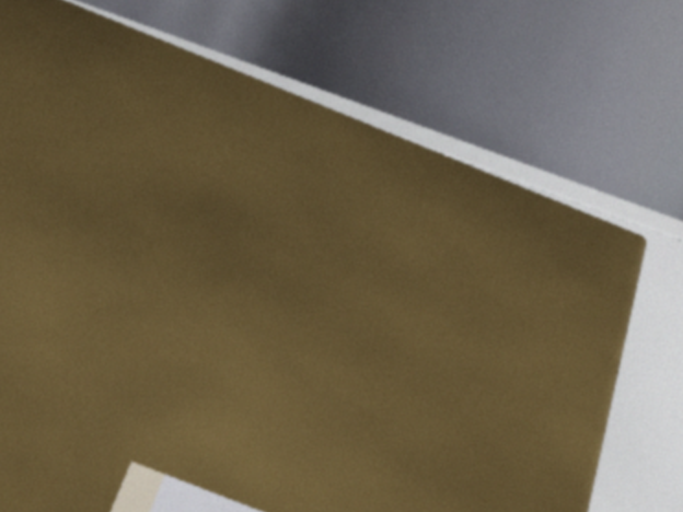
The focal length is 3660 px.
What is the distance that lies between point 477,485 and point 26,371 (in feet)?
0.46

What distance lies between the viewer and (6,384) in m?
1.06

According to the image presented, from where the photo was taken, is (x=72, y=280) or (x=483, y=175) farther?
(x=483, y=175)

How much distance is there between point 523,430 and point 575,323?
6.9cm

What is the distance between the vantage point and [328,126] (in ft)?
4.05

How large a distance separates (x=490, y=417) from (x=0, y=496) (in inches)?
7.13

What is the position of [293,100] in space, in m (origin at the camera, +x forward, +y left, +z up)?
(1.241, 0.016, 0.053)

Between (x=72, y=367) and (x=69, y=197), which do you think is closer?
(x=72, y=367)

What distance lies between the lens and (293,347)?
112.6 centimetres

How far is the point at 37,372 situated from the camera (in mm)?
1072

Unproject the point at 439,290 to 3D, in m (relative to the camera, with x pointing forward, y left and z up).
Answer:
(1.179, -0.031, -0.011)

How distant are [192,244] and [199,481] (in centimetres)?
11.7

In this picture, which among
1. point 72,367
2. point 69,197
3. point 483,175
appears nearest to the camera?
point 72,367

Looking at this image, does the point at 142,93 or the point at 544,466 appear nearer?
the point at 544,466

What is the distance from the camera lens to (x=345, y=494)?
3.530ft

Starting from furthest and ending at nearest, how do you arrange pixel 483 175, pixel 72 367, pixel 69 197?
pixel 483 175 > pixel 69 197 > pixel 72 367

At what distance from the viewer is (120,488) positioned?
3.416 ft

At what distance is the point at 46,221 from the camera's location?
3.721ft

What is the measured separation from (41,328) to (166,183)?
4.00 inches

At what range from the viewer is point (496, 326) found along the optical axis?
3.849 feet

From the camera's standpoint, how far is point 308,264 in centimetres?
116.5

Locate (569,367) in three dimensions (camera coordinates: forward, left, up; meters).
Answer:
(1.169, -0.073, -0.036)

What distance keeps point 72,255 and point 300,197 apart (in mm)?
100
